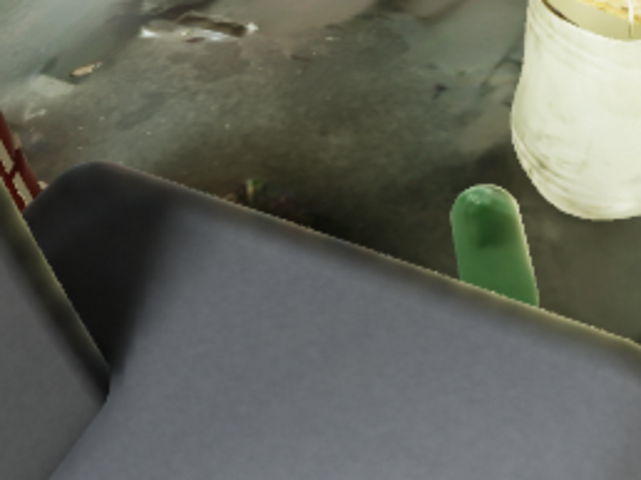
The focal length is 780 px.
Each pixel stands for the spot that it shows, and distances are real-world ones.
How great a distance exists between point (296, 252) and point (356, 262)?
0.114 feet

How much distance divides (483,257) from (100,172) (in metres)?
0.33

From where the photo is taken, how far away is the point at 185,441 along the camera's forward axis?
14.36 inches

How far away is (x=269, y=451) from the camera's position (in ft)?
1.17

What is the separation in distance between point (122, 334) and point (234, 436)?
95mm

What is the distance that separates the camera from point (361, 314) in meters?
0.40

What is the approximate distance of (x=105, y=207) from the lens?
48.9 centimetres

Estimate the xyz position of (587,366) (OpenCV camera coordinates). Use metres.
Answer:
(0.129, 0.061, 0.360)

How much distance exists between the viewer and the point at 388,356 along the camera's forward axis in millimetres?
382

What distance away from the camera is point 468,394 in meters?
0.36

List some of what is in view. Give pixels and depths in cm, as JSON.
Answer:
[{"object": "cream container", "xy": [624, 26], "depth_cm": 81.8}]

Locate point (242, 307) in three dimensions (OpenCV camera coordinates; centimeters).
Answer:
(-4.2, 3.6, 41.7)

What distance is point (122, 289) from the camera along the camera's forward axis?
438 millimetres

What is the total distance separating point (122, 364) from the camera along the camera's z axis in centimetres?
40.2
